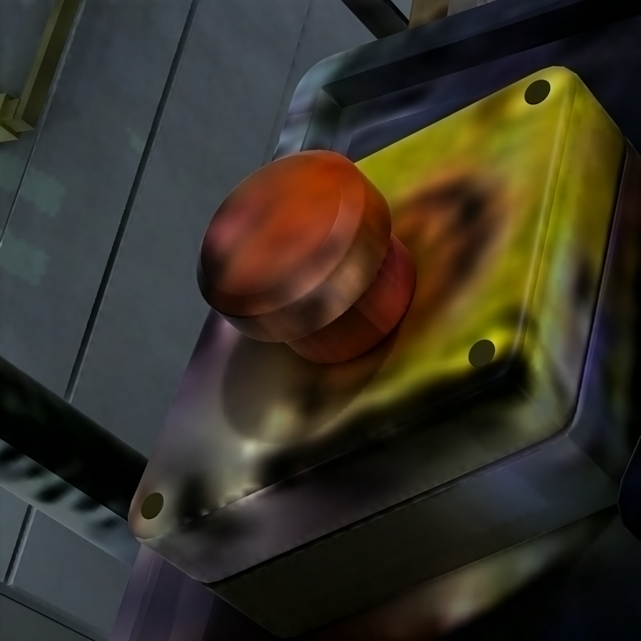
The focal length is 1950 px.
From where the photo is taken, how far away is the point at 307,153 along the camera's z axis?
0.40m

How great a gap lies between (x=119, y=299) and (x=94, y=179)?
0.205 feet

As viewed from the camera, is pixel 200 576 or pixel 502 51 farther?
pixel 502 51

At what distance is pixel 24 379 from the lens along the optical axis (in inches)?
22.26

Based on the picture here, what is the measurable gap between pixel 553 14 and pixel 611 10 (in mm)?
15

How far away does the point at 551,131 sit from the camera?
40.3cm

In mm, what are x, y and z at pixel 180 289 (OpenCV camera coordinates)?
(-74, -16, 1026)

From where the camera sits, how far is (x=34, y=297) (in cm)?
94.4

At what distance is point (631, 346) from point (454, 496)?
0.05 metres

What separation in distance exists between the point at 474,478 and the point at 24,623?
56.5cm

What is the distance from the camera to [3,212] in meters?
0.93

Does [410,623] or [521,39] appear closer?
[410,623]

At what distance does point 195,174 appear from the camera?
103.9 cm

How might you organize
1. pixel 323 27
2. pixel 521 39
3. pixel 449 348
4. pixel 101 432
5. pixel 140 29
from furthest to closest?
1. pixel 323 27
2. pixel 140 29
3. pixel 101 432
4. pixel 521 39
5. pixel 449 348

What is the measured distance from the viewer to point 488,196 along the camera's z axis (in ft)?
1.33

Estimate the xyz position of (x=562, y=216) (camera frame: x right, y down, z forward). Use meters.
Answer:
(0.049, -0.021, 0.397)

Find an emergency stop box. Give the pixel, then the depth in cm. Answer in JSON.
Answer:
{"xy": [449, 266], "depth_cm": 40.1}

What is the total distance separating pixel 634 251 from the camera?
1.381 feet
